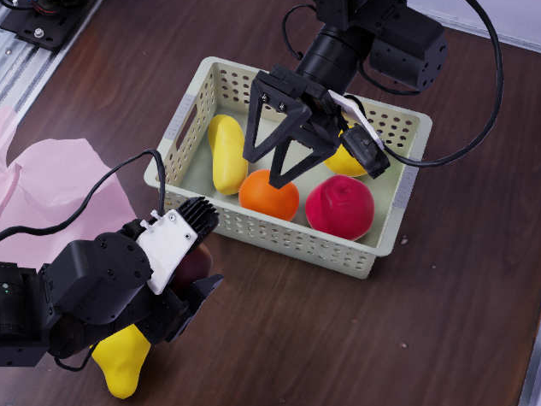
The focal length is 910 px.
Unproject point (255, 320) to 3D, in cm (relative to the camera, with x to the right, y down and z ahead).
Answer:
(-1.8, 13.7, 105.7)

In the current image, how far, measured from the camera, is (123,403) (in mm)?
997

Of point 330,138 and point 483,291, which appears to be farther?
point 483,291

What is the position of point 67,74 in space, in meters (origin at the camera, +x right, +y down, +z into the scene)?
(-0.282, -0.178, 1.252)

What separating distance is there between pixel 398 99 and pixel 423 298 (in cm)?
29.9

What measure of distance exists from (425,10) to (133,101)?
0.472 meters

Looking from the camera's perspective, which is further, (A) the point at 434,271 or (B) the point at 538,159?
(B) the point at 538,159

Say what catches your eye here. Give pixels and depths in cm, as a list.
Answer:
- bright red apple [343,208]: 105.7 cm
- short banana [232,138]: 114.9 cm

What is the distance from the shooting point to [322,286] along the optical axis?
1.084m

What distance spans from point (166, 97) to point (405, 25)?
42.3 centimetres

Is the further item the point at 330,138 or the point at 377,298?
the point at 377,298

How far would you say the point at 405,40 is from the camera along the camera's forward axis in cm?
91.0

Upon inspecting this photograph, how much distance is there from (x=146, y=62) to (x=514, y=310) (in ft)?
1.934

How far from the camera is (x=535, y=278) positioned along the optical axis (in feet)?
3.605

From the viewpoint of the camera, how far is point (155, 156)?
0.832 metres

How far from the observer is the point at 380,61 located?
0.939 m

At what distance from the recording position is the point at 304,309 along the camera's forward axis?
3.500ft

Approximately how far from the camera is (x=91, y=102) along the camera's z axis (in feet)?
4.026
